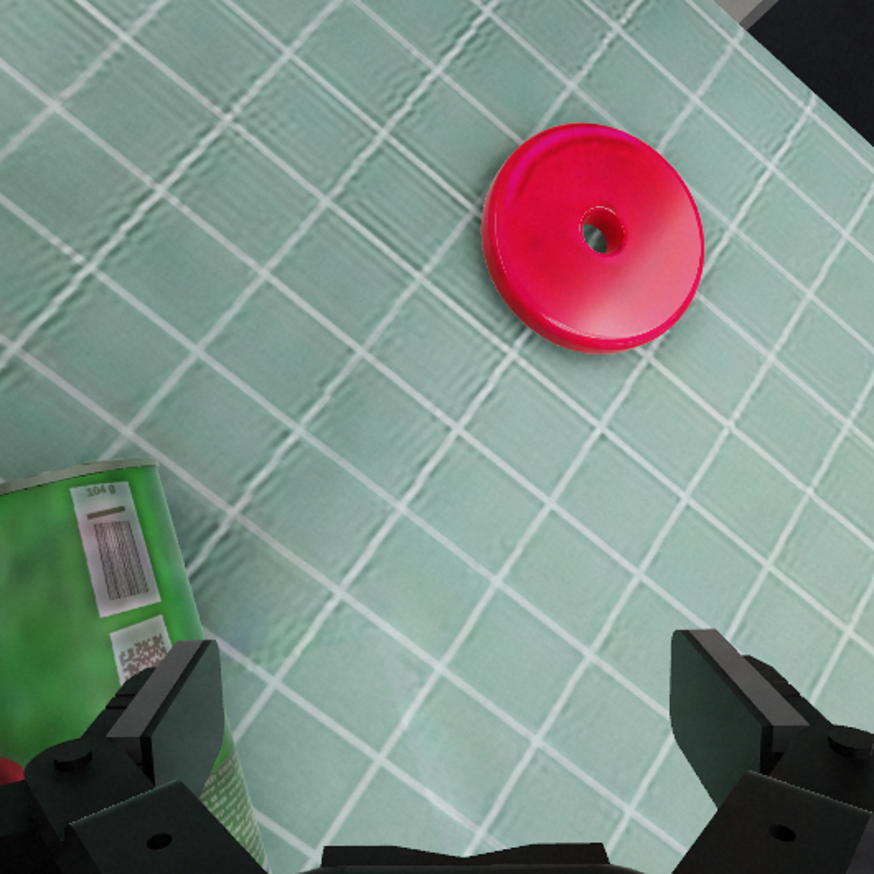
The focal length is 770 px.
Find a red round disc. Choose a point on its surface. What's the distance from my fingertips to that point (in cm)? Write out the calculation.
Where the fingertips would meet: at (443, 668), depth ≈ 15.1 cm
Red round disc: at (548, 248), depth ≈ 30.1 cm
Forward = object depth - fingertip depth = 30.1 - 15.1 = 15.0 cm
Right of the fingertips ≈ 5.1 cm
Down from the fingertips ≈ -12.1 cm
Total distance = √(forward² + right² + down²) = √(15.0² + 5.1² + (-12.1)²) = 19.9 cm
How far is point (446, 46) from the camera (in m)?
0.32
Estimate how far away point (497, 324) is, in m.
0.31
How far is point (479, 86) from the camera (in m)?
0.32
